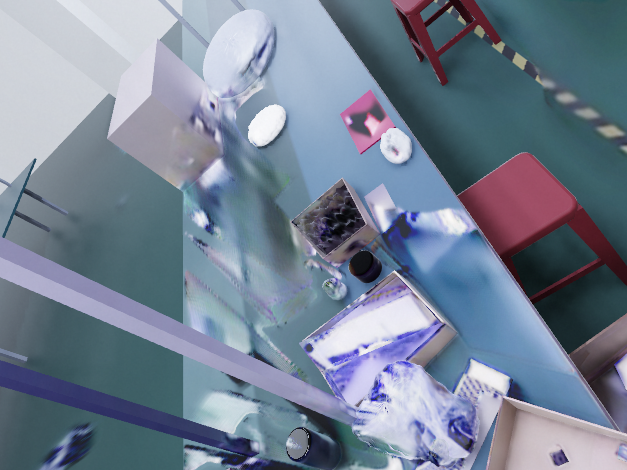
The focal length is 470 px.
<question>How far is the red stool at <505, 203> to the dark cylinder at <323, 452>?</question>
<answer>About 85 cm apart.</answer>
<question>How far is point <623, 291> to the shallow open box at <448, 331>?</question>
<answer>About 83 cm apart.</answer>
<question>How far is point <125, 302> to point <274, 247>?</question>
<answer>About 97 cm apart.</answer>
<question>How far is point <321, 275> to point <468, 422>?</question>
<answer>About 61 cm apart.</answer>
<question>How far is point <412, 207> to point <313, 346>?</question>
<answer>About 46 cm apart.</answer>
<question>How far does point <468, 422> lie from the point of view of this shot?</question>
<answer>Around 86 cm.</answer>
